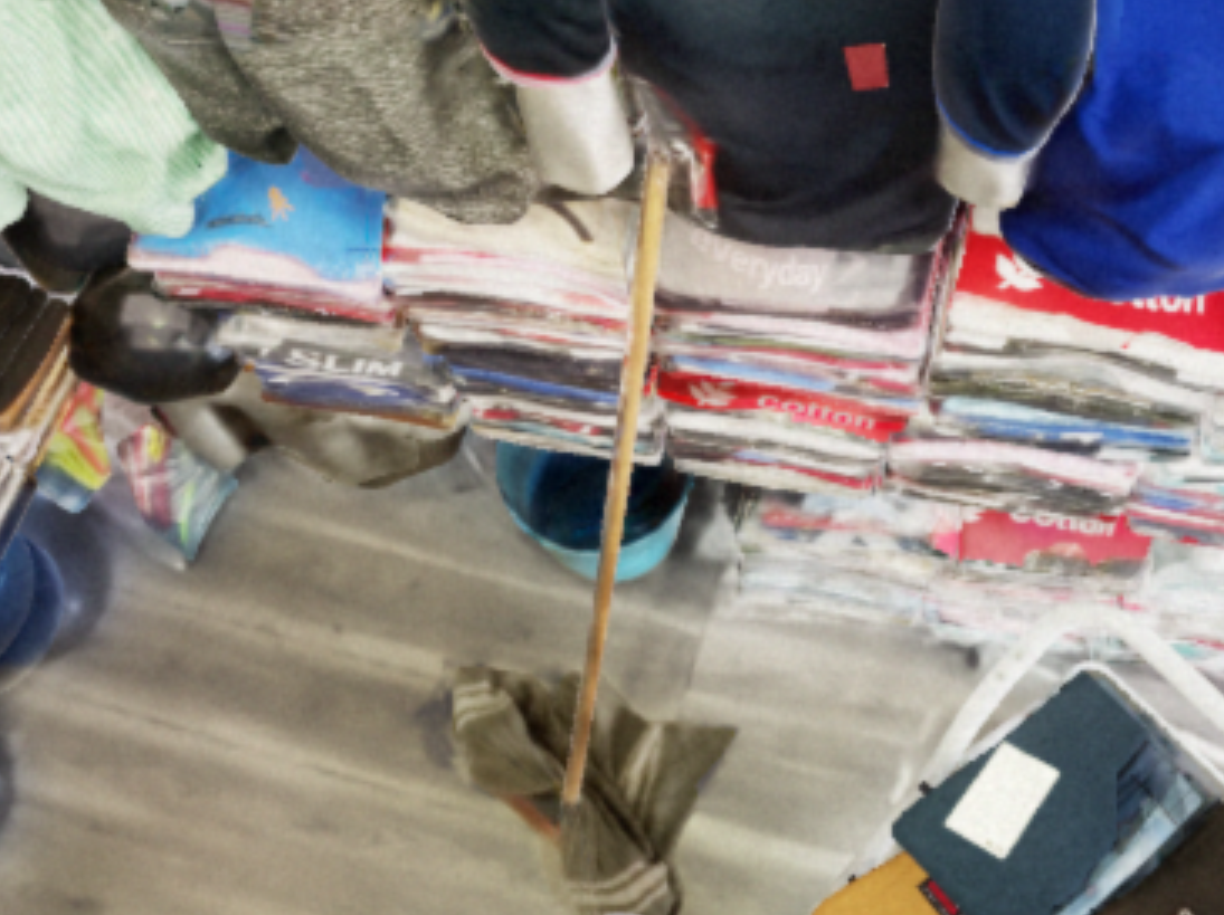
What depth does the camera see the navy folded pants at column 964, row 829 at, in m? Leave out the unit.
1.64

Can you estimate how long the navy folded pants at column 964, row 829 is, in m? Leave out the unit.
0.27

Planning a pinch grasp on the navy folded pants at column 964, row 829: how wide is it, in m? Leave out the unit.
0.16

